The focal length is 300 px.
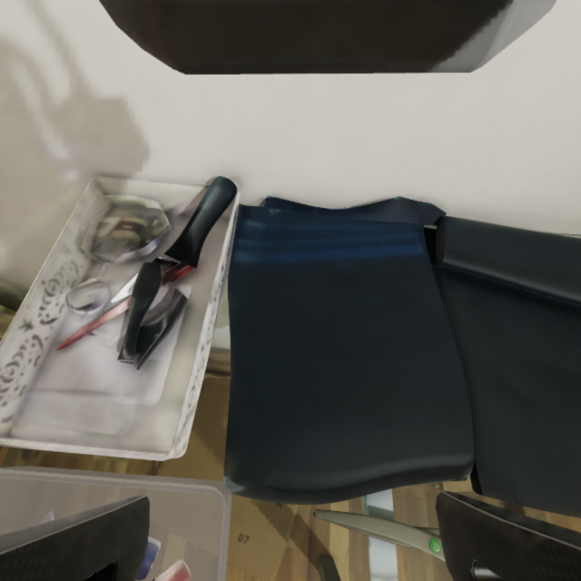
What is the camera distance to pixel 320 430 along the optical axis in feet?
0.771

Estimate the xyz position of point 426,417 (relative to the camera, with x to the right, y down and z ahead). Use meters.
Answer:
(0.112, 0.104, 0.243)

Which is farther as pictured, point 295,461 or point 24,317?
point 24,317

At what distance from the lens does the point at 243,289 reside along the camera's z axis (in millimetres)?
289

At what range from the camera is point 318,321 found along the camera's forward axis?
0.276 meters

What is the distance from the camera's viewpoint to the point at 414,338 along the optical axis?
0.892ft

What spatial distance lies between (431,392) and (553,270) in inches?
7.17

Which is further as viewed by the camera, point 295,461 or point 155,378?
point 155,378

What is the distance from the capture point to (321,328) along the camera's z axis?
0.895 ft

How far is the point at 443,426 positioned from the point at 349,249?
182 mm

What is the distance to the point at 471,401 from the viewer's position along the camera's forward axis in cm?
25.7

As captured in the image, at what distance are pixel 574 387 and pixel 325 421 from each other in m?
0.229

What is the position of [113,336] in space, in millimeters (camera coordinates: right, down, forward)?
(-172, 45, 288)

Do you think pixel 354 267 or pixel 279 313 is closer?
pixel 279 313

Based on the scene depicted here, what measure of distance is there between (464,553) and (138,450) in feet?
0.840

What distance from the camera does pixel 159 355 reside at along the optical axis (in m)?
0.281

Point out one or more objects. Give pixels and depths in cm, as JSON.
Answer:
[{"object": "thin red rod", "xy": [75, 336], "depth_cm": 28.1}, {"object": "small round disc", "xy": [93, 290], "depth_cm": 30.2}]

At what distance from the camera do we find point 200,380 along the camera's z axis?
261 mm
